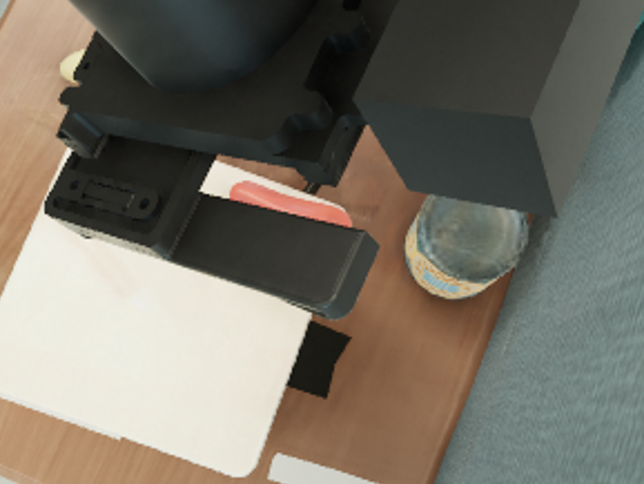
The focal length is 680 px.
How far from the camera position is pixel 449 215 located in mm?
413

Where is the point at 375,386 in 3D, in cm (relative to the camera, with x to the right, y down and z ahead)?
(3.4, 9.5, 43.5)

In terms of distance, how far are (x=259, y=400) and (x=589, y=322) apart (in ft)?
0.51

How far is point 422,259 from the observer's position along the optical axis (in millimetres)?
417

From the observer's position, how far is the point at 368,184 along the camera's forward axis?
1.550 feet

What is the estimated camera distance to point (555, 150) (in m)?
0.10

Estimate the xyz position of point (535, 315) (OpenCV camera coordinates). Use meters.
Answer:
(0.113, 0.041, 0.367)

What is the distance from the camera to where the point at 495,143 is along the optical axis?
3.63 inches

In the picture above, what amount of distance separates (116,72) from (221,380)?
0.619ft

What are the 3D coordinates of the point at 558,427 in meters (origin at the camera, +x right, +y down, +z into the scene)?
(0.093, 0.074, 0.266)

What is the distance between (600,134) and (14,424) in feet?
1.30

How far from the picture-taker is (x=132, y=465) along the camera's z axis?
1.361 feet

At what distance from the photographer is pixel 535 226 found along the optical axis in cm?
46.0

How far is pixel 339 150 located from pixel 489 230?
0.913 feet

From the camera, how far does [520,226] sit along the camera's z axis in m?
0.41

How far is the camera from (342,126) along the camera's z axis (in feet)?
0.49
